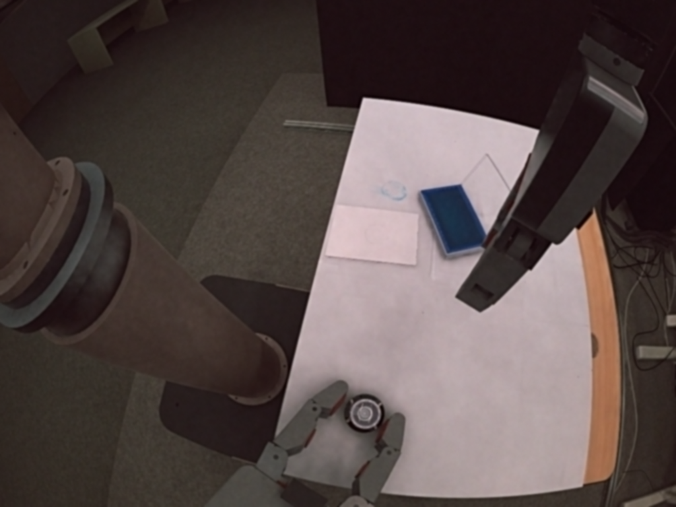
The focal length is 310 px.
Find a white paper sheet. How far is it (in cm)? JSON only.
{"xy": [360, 240], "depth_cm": 51.2}
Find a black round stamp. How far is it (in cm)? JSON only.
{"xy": [364, 408], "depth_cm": 32.2}
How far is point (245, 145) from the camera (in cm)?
153.6
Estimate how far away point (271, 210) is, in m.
1.310
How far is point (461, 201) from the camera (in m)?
0.528
